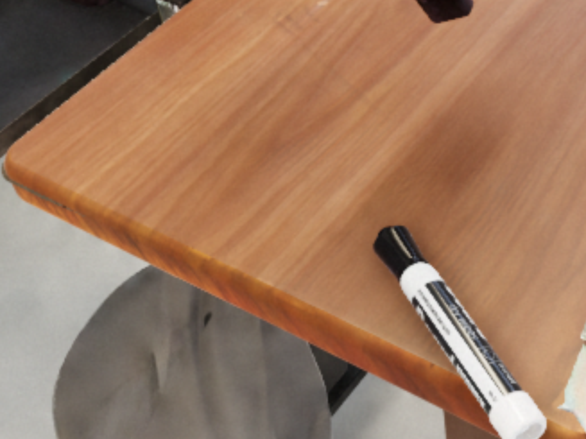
From this vantage point, how far off is the spot at pixel 534,106? Roughly is fine. Say it as you would aloud.
Answer:
Fifty-two centimetres.
Please report how much more distance separates the camera from the spot at pixel 276,375 than from the spot at pixel 226,58. Roughly is fine. Say it as you would aloud.
Answer:
Forty-two centimetres.
From where this photo was taken, how far away is the spot at pixel 163,348? Roughly is fine. Say it as you would aloud.
Answer:
Ninety-eight centimetres.
So which is further, the spot at pixel 332,402 or the spot at pixel 531,49?
Answer:
The spot at pixel 332,402.
Straight-line distance, the spot at pixel 534,106 to the spot at pixel 226,58? Roughly is fine. Say it as you would aloud.
Answer:
Eighteen centimetres.
